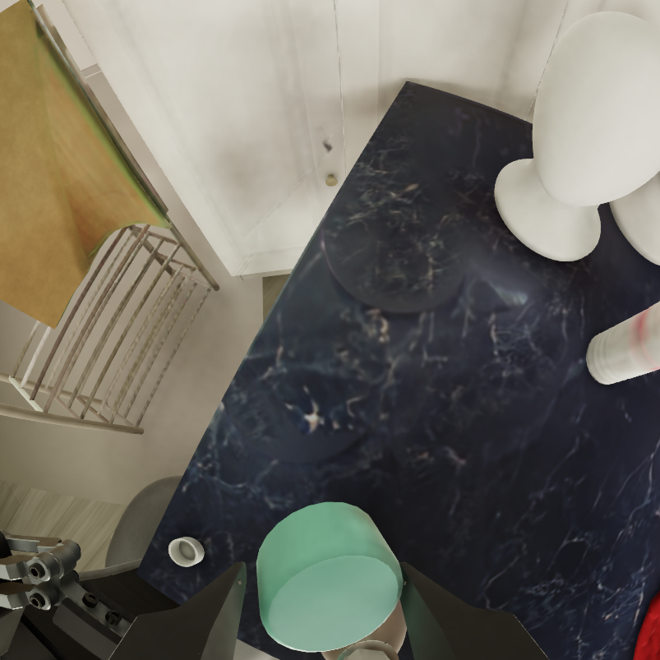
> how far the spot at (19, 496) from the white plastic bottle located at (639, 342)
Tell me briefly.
Looks like 187.9 centimetres.
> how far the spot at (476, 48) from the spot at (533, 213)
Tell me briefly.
Looks like 33.8 centimetres.
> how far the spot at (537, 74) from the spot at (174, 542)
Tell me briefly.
Looks like 89.0 centimetres.
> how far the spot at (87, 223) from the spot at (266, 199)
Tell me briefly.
Looks like 41.2 centimetres.
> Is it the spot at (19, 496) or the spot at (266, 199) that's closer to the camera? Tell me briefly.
The spot at (266, 199).
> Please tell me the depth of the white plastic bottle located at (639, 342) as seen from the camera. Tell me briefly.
About 25.5 centimetres from the camera.
